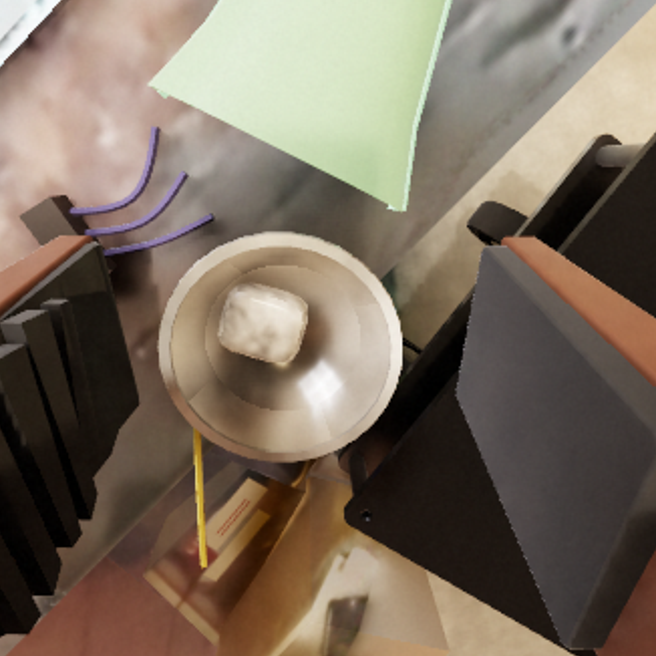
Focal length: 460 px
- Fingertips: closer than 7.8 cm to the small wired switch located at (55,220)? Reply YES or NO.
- YES
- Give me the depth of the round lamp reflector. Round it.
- 7 cm
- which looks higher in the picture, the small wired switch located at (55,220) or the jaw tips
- the small wired switch located at (55,220)
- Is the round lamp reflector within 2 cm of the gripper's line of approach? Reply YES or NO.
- YES
